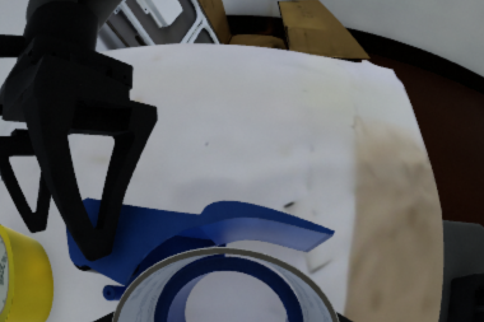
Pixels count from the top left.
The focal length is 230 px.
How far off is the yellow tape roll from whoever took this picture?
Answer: 10.3 centimeters
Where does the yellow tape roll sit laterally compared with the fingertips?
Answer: 16.3 centimeters to the left
